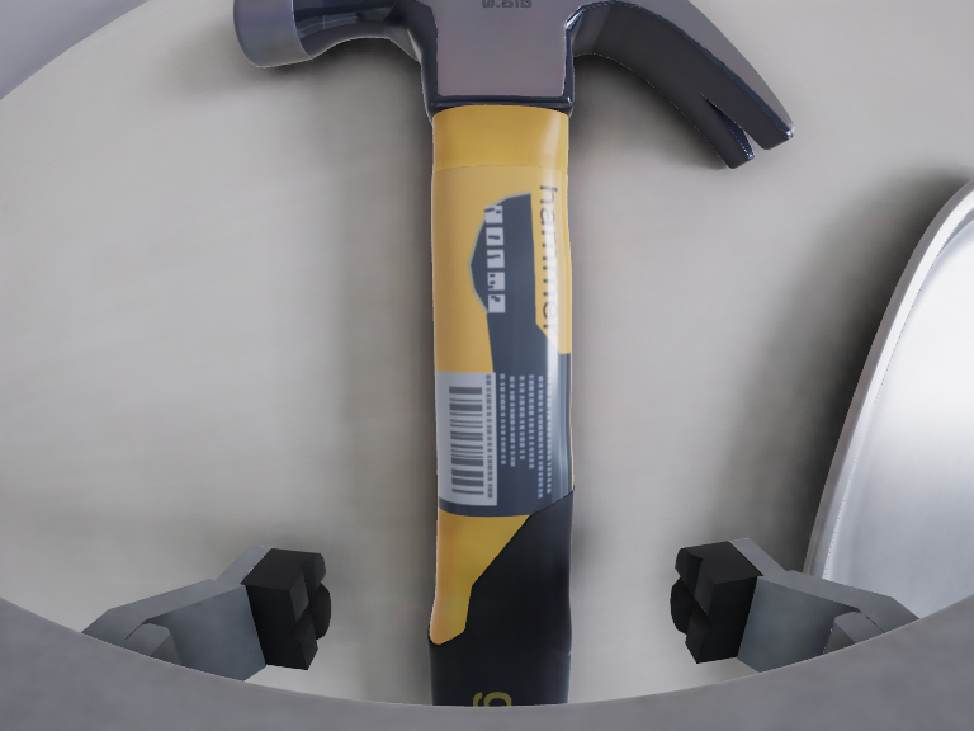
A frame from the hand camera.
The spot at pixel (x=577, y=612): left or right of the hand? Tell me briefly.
Going by the photo, right.
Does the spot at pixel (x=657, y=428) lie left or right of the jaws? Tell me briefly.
Right!
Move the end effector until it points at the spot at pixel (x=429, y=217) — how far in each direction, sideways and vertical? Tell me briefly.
Jog 15 mm to the left and 71 mm up.
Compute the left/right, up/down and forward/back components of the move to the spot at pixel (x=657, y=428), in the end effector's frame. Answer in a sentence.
Go 34 mm to the right, 27 mm up and 17 mm forward.
